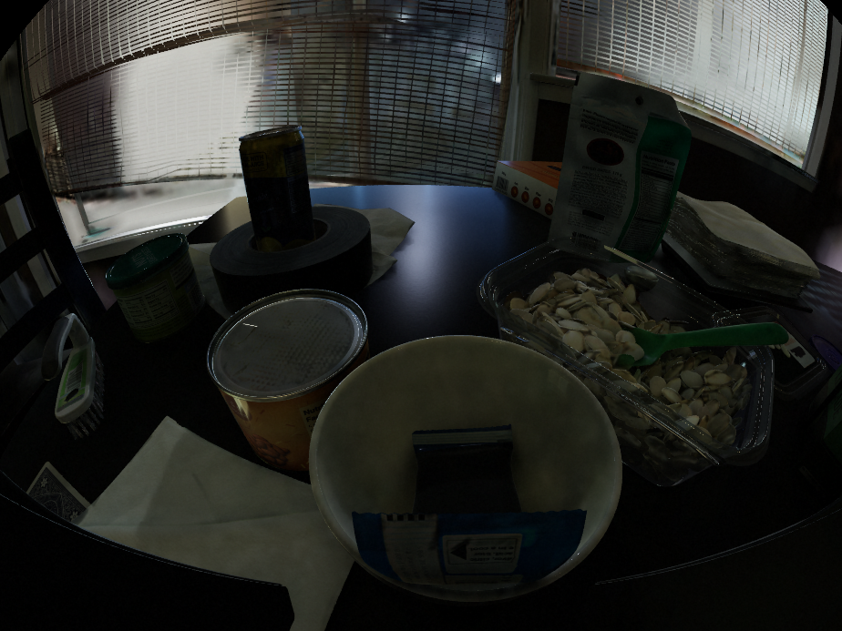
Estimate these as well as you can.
how far is the hand from pixel column 212, row 465 at the finger tips
In mm, please. Answer in JSON.
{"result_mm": 166}
how far ahead along the gripper direction is the packet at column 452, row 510
In mm, please. Answer in JSON.
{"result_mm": 55}
How far should the end effector advance along its axis to be level with the dark tray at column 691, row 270, in mm? Answer in JSON.
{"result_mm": 253}
